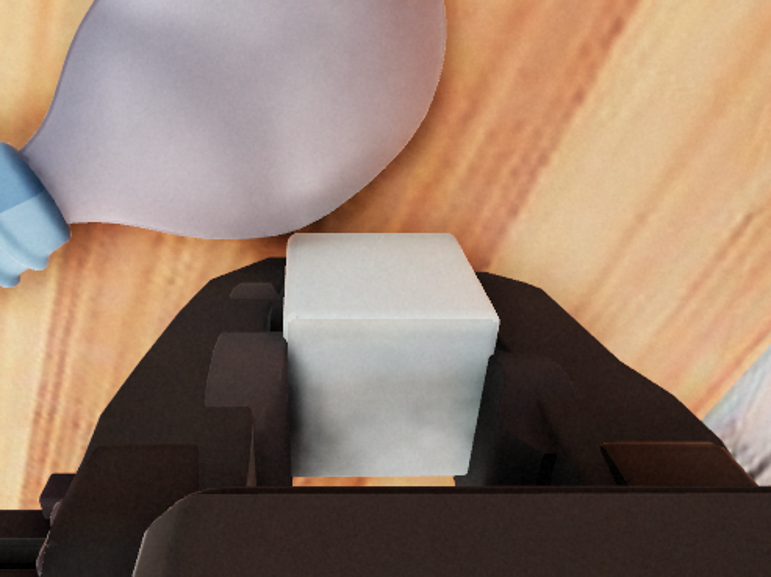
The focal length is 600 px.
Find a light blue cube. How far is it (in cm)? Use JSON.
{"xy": [399, 333], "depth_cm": 6.6}
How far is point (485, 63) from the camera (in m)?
0.075
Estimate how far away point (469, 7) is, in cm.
7.2
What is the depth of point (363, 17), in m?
0.062
